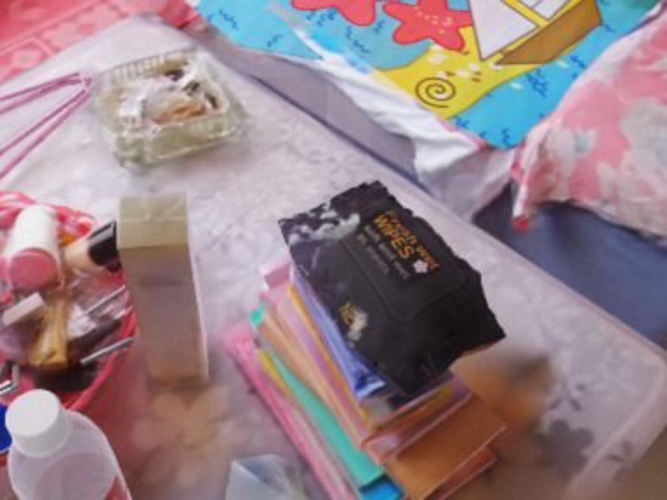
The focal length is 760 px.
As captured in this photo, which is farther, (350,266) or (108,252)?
(108,252)

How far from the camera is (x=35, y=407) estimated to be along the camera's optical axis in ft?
1.389

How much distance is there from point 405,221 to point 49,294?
0.312 metres

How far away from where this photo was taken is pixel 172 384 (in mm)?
688

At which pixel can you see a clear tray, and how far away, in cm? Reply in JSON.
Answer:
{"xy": [172, 89], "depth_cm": 91.8}

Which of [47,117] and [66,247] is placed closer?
[66,247]

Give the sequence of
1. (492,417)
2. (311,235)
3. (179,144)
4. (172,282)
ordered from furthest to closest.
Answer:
(179,144)
(492,417)
(311,235)
(172,282)

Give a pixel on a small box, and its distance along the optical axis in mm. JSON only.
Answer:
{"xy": [162, 285], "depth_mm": 570}

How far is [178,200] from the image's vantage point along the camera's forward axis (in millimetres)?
560

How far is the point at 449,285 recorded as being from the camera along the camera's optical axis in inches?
22.72

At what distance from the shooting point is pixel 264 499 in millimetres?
626

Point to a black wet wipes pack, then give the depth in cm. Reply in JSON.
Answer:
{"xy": [348, 250], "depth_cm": 59.5}

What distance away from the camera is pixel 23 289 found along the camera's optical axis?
2.032 ft

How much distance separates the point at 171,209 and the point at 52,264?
14.3cm

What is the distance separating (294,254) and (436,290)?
0.382 ft

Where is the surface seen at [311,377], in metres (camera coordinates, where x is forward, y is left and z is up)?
(0.657, 0.019, -0.110)

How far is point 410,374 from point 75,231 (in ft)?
1.140

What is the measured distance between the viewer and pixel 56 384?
585mm

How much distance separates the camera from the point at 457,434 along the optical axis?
0.642 meters

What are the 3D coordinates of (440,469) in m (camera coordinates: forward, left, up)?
(0.622, -0.087, -0.178)
